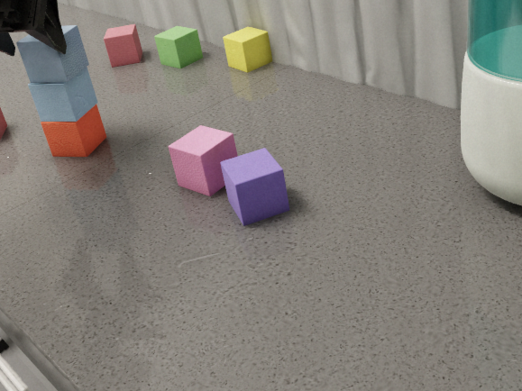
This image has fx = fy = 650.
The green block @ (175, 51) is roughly 7.3 cm across.
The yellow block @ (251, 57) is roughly 7.4 cm across.
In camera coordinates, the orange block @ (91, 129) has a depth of 87.5 cm.
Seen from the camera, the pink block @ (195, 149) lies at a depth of 72.4 cm.
